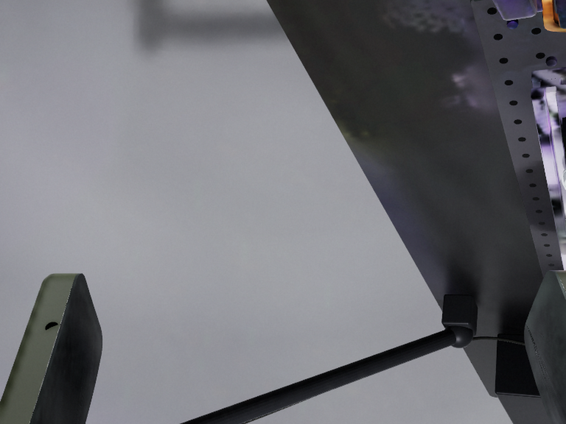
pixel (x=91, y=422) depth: 122.0 cm
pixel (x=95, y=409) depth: 123.0 cm
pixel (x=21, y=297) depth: 124.8 cm
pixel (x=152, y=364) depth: 130.2 cm
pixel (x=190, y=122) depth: 153.3 cm
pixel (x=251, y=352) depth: 139.3 cm
